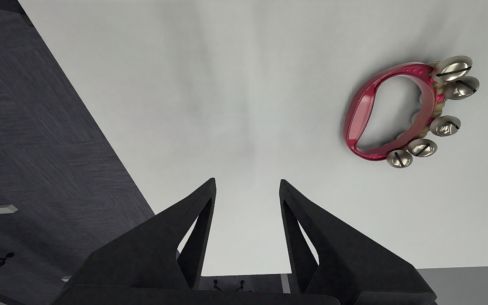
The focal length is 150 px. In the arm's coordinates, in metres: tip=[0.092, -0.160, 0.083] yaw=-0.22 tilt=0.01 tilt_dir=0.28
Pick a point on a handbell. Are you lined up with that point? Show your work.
Handbell: at (454, 87)
Where the gripper would land: (247, 137)
Offset right in the image ≈ 0.175 m
Offset up in the image ≈ 0.063 m
Image right, in the arm's axes = (cos(yaw), sin(yaw)) = (cos(-0.22), sin(-0.22)) = (0.976, -0.218)
Image up, in the arm's axes = (-sin(yaw), cos(yaw)) = (0.218, 0.976)
Move = offset right * image right + offset up * image up = 0.175 * (0.976, -0.218) + 0.063 * (0.218, 0.976) = (0.185, 0.023) m
New position = tip + move = (0.092, -0.160) + (0.185, 0.023) = (0.277, -0.137) m
Length of the move = sqrt(0.185^2 + 0.023^2) = 0.186 m
Lined up (within 0.02 m)? 0.186 >= 0.02, so no
